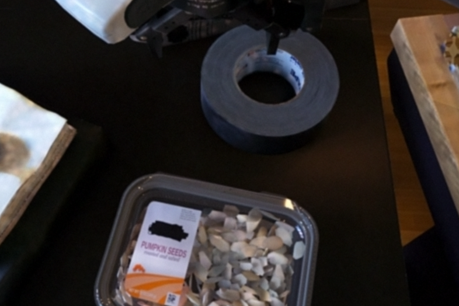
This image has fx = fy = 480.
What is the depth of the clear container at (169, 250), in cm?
42.8
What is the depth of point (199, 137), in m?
0.562
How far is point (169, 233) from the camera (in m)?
0.443
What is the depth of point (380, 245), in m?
0.503
